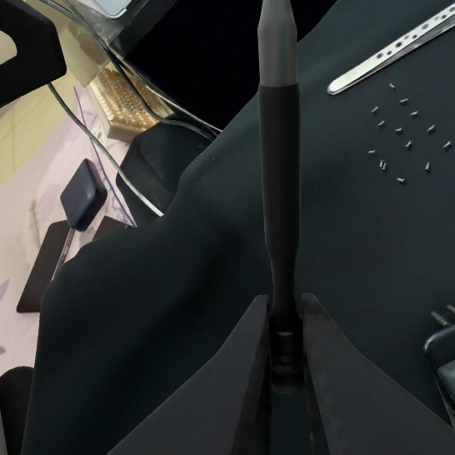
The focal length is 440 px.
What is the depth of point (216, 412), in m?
0.061
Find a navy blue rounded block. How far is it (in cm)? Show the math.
Pixel: (82, 207)
Opposite edges: (68, 221), (99, 173)
Apparent span = sqrt((99 - 68)^2 + (221 - 173)^2) = 57 px
Real span: about 9.4 cm
Distance from the camera = focal length * real span / apparent span = 440 * 9.4 / 57 = 72.6 cm
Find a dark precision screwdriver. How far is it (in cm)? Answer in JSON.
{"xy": [280, 162], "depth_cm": 8.4}
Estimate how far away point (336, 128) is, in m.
0.268
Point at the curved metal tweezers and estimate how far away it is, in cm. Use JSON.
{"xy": [432, 27], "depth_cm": 25.5}
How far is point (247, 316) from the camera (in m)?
0.097
